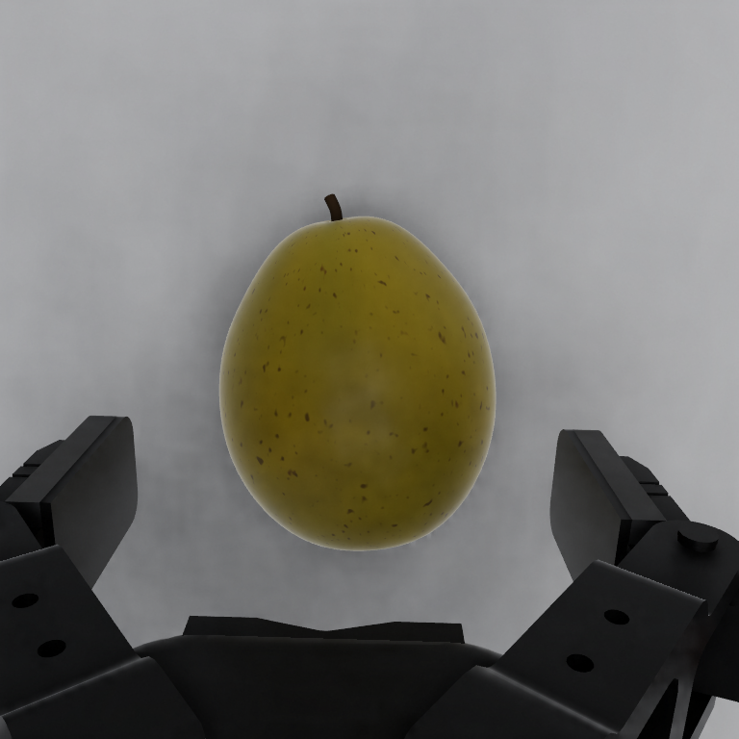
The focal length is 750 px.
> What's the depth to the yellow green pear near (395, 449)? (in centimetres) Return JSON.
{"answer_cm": 13.4}
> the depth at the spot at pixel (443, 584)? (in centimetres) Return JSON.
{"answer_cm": 20.8}
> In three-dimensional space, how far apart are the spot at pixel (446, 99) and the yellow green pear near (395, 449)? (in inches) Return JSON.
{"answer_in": 3.3}
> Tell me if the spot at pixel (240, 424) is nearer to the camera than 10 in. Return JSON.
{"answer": true}
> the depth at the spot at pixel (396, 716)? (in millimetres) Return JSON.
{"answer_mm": 71}
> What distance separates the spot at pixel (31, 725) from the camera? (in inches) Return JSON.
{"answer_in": 2.3}
